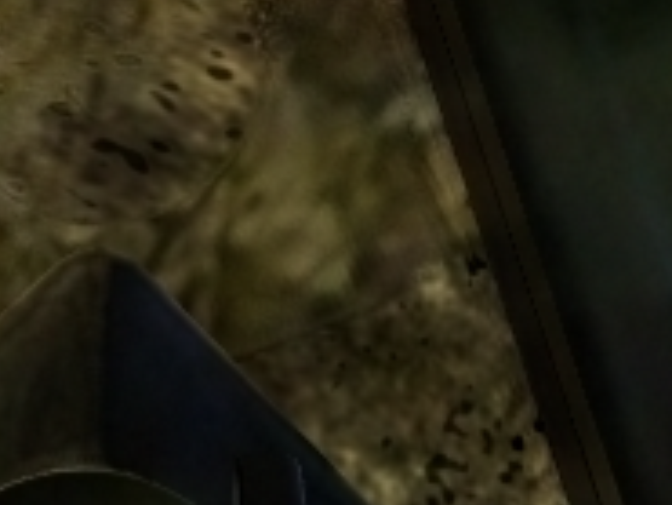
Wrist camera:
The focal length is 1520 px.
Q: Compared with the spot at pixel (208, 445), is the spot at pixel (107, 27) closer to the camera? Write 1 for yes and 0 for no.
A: 0
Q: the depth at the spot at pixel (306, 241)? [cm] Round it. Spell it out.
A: Forty-six centimetres
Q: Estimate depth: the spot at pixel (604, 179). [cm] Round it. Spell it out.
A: Forty-two centimetres
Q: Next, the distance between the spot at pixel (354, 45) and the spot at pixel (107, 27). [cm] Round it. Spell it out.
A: Eight centimetres
